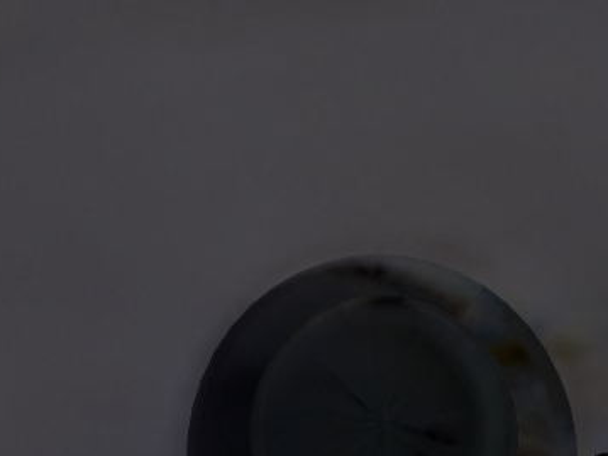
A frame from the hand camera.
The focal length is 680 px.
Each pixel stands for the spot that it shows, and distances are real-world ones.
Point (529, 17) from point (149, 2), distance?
3.1 inches.
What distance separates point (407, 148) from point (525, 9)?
1.6 inches.
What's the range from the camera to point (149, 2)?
5.7 inches.
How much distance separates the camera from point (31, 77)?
5.5 inches.
